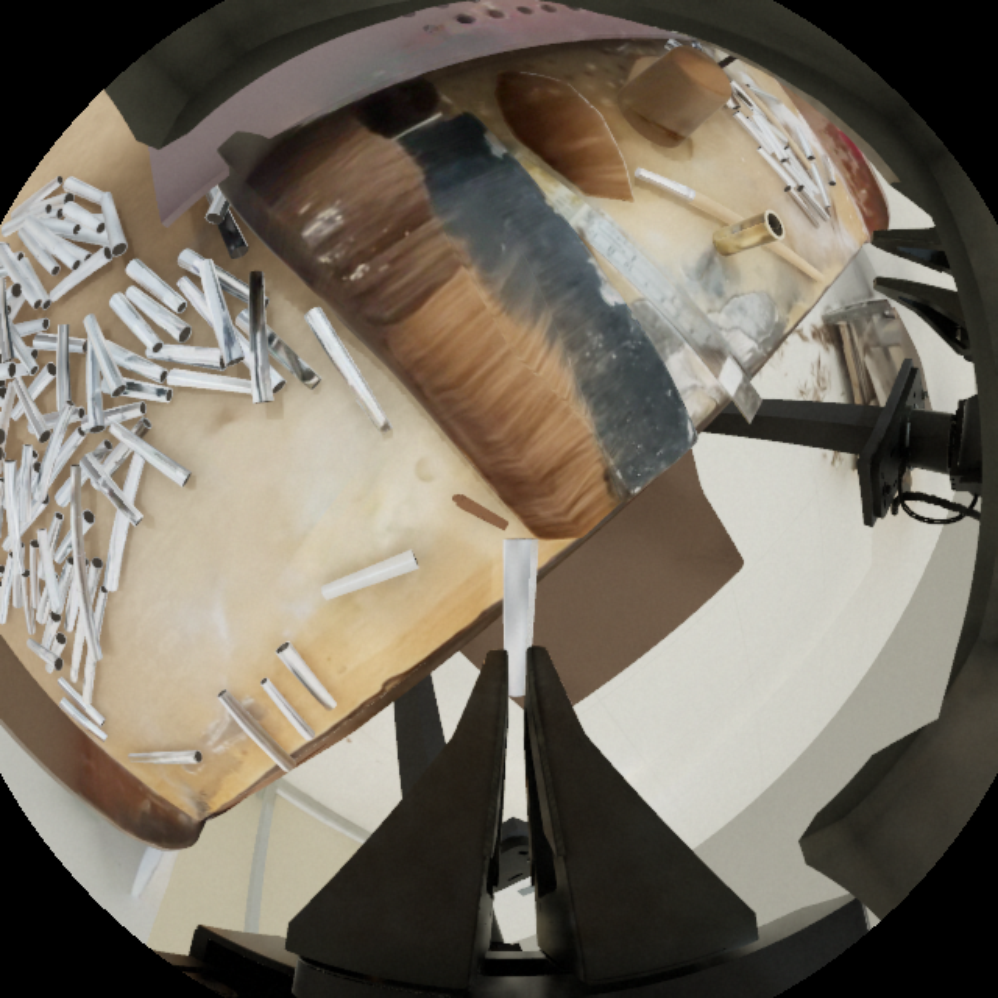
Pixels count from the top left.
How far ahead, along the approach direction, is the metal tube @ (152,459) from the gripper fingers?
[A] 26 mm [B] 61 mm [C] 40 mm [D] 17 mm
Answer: [C] 40 mm
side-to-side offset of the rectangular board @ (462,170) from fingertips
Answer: left: 19 mm
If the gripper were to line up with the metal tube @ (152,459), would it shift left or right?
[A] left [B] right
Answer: [A] left
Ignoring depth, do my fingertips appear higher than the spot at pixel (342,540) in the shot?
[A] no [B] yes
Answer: [A] no
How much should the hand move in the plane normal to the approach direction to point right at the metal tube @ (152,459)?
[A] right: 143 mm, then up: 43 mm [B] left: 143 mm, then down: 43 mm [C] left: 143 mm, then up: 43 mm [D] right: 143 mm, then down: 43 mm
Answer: [C] left: 143 mm, then up: 43 mm
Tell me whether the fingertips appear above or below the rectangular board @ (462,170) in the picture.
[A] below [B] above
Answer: [A] below
